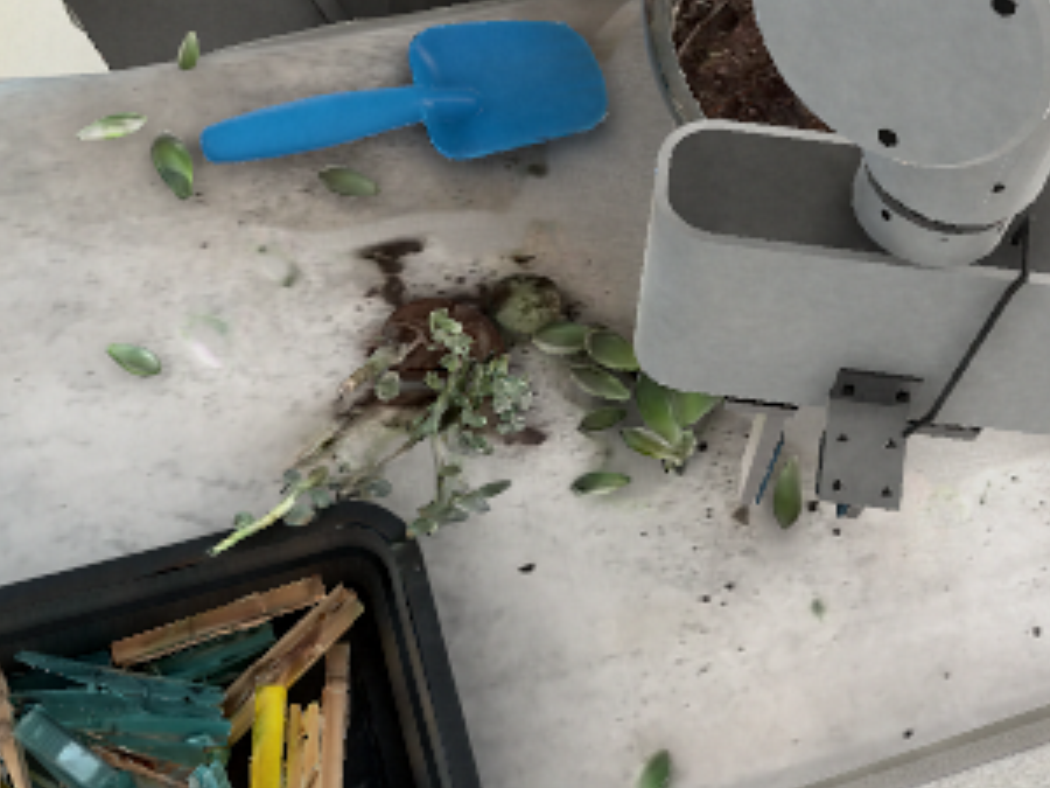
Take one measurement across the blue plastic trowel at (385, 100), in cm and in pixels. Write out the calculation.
Real size ≈ 18.4 cm
Endpoints: (221, 121), (601, 73)
Size in the image = √((601 - 221)² + (121 - 73)²) = 383 px
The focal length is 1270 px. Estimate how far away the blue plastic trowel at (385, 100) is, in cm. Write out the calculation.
Depth = focal length × real size / size in the image = 1270 × 18.4 / 383 = 61.0 cm
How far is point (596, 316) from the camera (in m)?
0.590
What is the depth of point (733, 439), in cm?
57.6
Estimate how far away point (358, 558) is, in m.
0.505
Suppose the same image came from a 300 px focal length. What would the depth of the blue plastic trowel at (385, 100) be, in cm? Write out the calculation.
Depth = focal length × real size / size in the image = 300 × 18.4 / 383 = 14.4 cm
